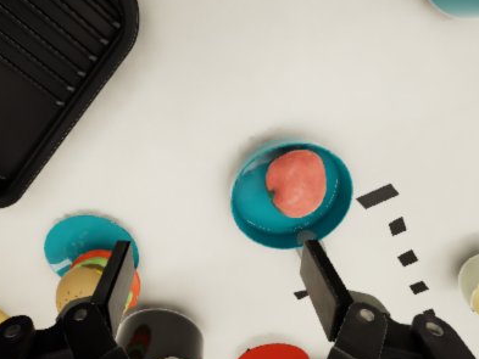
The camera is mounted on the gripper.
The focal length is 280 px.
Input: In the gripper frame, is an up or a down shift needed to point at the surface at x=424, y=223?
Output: Down.
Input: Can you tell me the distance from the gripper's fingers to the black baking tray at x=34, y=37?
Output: 21.8 centimeters.
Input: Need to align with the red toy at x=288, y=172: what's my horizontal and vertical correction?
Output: Right: 6.1 centimeters, then up: 0.2 centimeters.
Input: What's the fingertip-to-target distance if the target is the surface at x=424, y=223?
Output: 28.0 centimeters.
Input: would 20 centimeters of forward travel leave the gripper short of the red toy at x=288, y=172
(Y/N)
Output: N.
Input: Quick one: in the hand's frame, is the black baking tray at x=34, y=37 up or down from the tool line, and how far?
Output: Up: 10.4 centimeters.
